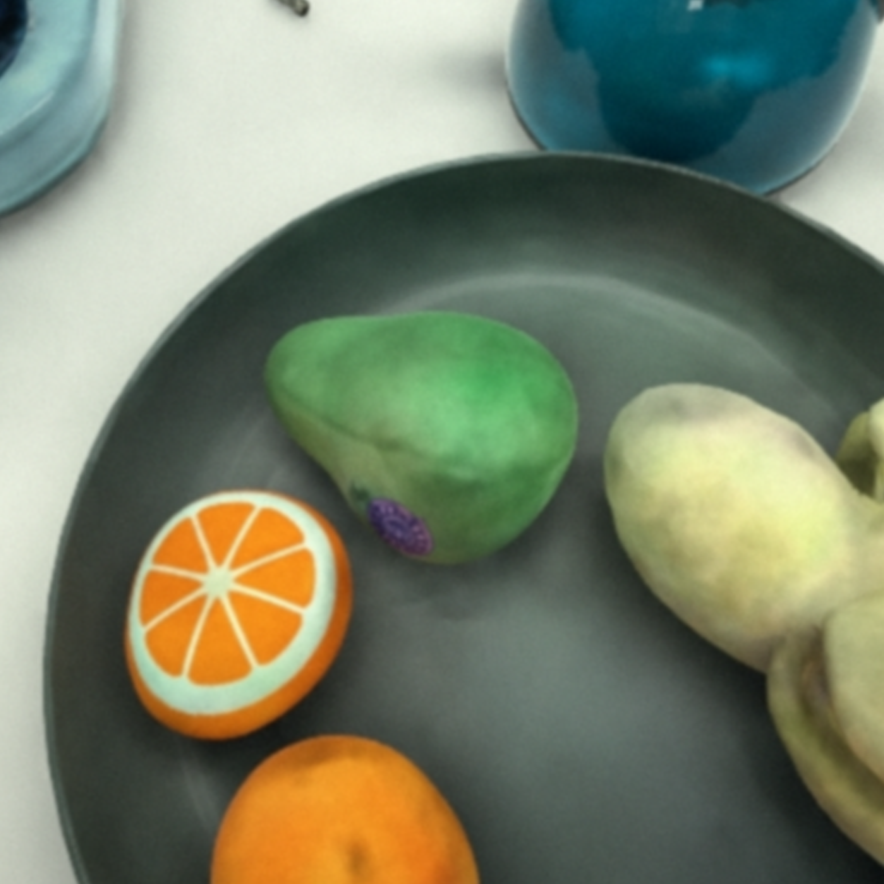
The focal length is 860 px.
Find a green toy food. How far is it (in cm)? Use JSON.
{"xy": [415, 458], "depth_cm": 19.7}
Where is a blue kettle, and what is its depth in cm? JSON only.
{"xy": [772, 65], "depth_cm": 24.7}
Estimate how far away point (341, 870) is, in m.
0.167
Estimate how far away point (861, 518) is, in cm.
18.9
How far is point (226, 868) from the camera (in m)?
0.178
